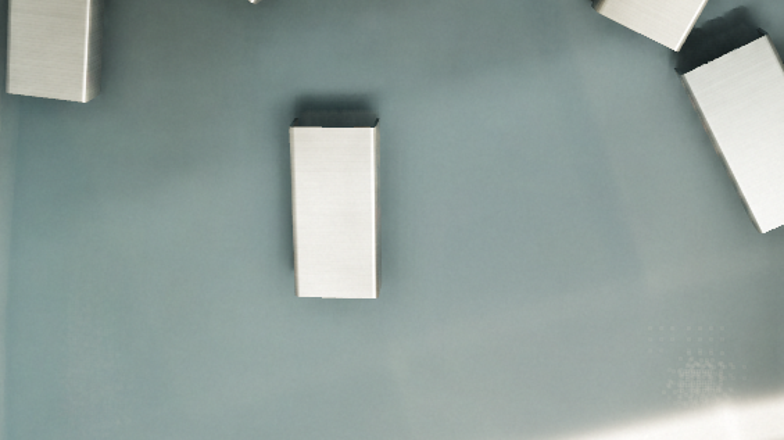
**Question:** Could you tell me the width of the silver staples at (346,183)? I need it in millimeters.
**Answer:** 13

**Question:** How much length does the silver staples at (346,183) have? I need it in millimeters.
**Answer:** 26

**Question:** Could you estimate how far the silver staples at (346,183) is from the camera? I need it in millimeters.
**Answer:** 156

